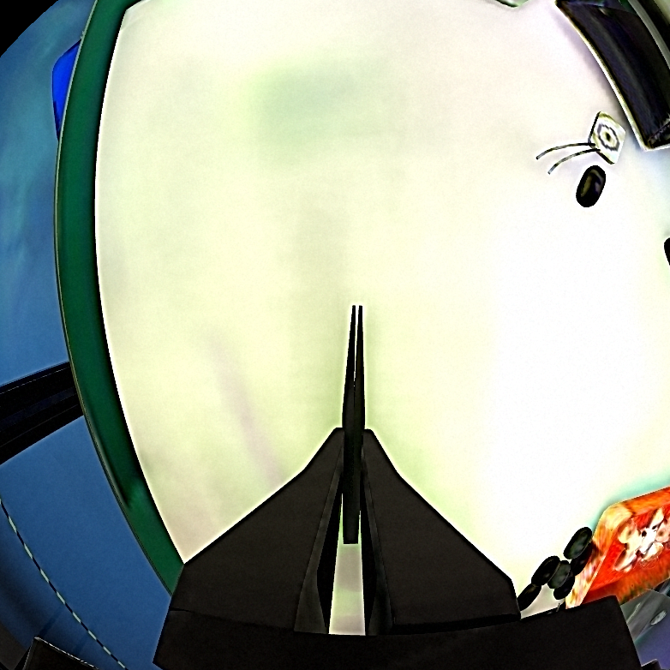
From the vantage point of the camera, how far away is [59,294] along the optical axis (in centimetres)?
11.9

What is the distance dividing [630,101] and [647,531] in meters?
0.23

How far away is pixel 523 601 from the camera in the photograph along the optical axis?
0.382 feet

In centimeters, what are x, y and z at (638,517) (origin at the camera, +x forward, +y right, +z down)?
(11.0, 16.6, 9.6)

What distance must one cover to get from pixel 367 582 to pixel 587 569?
0.451ft

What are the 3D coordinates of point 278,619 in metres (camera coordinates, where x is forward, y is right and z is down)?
(0.031, -0.008, 0.035)

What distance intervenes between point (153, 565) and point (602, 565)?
0.853 ft

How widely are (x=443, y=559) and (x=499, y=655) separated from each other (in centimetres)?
1.8

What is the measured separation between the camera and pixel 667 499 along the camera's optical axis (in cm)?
9.3

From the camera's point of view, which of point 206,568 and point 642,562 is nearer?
point 206,568

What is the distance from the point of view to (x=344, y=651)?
2.8 cm

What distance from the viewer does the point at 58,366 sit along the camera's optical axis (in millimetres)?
456

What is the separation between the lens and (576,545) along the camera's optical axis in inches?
4.33

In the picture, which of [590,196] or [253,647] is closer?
[253,647]

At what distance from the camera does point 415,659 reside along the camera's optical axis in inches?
1.03

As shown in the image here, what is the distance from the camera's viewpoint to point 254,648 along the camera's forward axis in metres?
0.03
